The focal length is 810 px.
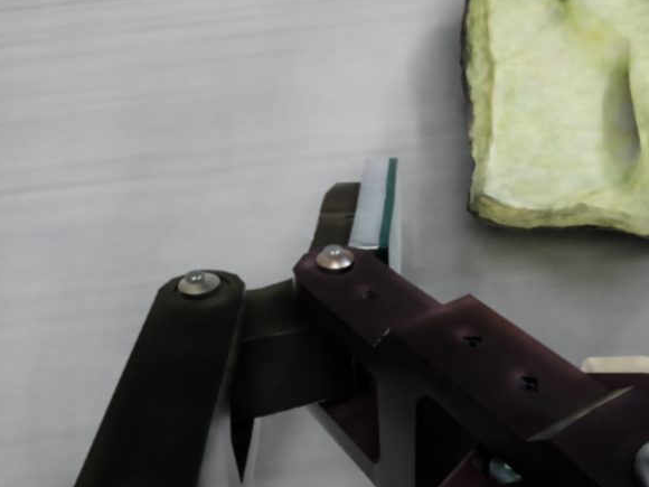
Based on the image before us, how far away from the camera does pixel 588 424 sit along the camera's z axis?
0.075 meters

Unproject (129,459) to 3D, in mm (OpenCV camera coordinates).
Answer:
(-20, 22, 87)

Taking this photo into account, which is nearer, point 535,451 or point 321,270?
point 535,451

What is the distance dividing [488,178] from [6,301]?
105 mm

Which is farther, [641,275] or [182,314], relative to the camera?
[641,275]

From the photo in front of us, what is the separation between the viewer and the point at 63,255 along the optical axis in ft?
0.597

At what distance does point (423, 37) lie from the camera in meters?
0.183

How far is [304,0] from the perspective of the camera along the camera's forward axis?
18.9 cm

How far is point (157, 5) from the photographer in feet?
0.635

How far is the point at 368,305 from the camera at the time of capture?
0.352 feet

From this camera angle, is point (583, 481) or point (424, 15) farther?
point (424, 15)

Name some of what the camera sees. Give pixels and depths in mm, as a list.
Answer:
- yellow green sponge (577, 124): 158 mm

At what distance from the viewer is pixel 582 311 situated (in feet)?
0.538

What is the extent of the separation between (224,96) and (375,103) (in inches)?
1.35

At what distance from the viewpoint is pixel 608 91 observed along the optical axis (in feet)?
0.530

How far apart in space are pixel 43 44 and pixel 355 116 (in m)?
0.076

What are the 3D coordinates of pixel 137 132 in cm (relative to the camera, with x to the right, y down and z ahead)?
(-4.2, -2.5, 18.7)

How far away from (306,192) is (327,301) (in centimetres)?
7.2
